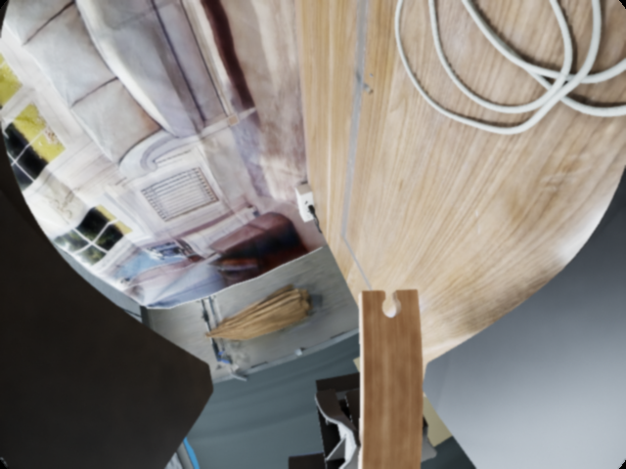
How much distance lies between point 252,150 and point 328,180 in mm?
212

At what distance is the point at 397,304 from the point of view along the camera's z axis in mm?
165

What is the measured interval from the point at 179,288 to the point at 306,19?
1102 millimetres

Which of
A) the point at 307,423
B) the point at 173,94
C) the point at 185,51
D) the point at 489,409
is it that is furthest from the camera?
the point at 307,423

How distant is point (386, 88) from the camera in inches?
11.00

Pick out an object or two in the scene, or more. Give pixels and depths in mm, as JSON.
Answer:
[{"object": "white power outlet box", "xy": [303, 195], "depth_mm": 875}, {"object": "flat wooden board", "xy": [388, 349], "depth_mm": 148}]

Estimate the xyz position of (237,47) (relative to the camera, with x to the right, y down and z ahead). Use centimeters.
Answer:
(-15.4, -38.0, 43.2)

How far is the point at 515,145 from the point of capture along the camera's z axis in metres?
0.150

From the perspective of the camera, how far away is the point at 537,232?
0.155 metres

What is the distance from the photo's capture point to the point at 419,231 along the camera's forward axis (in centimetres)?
33.8

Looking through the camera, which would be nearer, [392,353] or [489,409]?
[489,409]

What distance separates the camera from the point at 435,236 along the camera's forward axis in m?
0.304

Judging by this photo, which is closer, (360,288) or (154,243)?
(360,288)

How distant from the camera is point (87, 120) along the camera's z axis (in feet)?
1.303

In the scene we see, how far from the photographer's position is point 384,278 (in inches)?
20.56

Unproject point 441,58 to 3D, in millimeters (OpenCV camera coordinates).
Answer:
(110, -151, 174)

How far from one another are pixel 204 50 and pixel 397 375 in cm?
57.9

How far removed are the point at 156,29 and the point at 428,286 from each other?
63.5 cm
